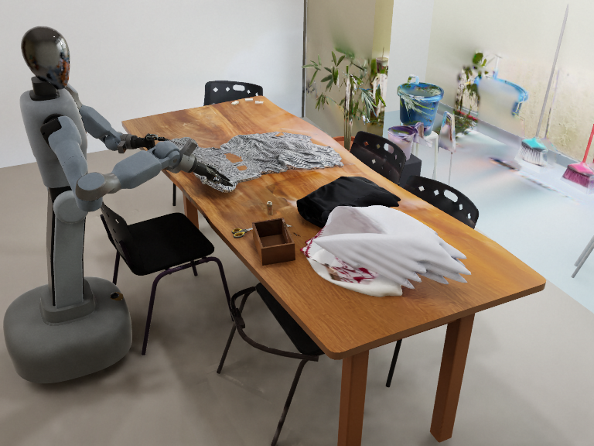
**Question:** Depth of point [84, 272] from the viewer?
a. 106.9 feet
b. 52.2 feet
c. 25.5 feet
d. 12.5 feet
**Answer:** d. 12.5 feet

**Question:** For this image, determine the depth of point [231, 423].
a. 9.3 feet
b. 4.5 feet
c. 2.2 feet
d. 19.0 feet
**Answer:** a. 9.3 feet

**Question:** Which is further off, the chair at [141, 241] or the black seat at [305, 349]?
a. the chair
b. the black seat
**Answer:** a. the chair

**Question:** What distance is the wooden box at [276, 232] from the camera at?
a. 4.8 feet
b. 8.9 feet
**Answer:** b. 8.9 feet

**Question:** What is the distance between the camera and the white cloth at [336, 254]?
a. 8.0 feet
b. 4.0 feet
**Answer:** a. 8.0 feet

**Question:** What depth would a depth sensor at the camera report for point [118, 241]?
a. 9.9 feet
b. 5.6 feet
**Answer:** a. 9.9 feet

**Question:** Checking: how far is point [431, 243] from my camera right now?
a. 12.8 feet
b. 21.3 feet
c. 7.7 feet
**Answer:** c. 7.7 feet

